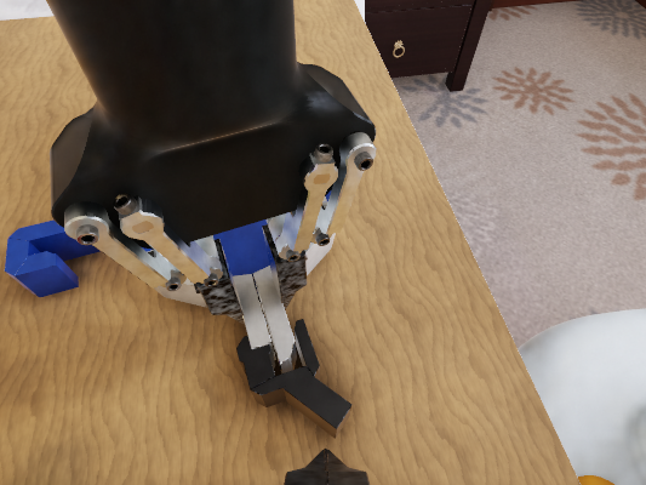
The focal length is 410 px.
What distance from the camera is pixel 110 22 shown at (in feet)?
0.228

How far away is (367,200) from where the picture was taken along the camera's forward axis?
0.889 feet

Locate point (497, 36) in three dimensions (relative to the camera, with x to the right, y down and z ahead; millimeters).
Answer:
(697, -820, 1650)

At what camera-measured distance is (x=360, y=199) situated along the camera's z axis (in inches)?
10.68

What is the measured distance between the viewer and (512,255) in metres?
1.054

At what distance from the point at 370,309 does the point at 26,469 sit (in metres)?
0.174

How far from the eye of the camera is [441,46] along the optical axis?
1.296 meters

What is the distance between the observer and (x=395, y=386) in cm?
20.3

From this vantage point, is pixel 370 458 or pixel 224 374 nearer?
pixel 370 458

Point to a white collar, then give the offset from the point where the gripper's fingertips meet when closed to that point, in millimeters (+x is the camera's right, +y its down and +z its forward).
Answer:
[284, 387], offset (-18, -19, 20)

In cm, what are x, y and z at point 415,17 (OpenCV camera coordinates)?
(26.8, -65.5, 120.3)

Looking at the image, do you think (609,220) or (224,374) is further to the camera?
(609,220)

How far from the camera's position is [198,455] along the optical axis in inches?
7.27

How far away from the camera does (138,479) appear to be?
0.179 m

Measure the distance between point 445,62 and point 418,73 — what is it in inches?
3.48

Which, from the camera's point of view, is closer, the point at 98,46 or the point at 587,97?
the point at 98,46

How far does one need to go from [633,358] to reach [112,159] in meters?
0.761

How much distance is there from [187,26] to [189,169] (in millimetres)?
45
